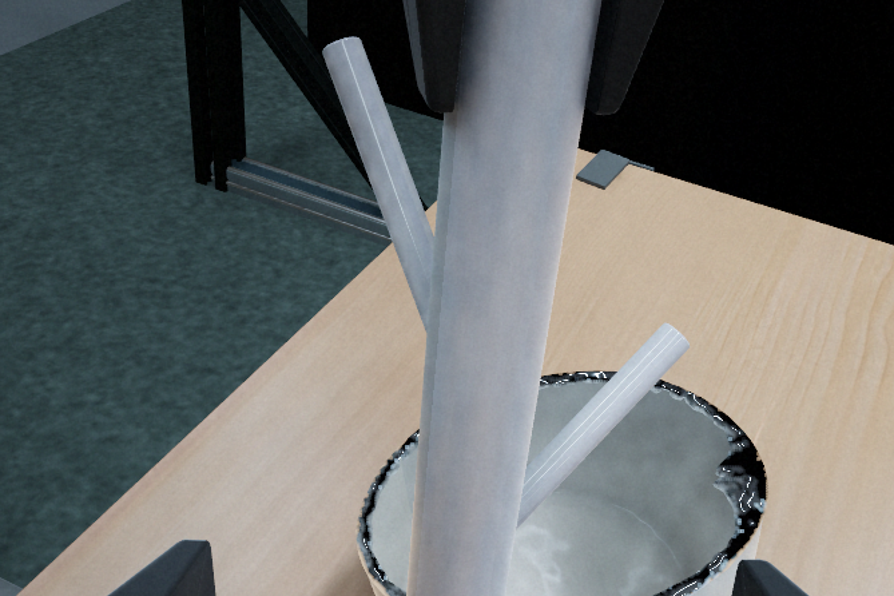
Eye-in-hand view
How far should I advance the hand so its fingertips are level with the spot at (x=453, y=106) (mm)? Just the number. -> 58
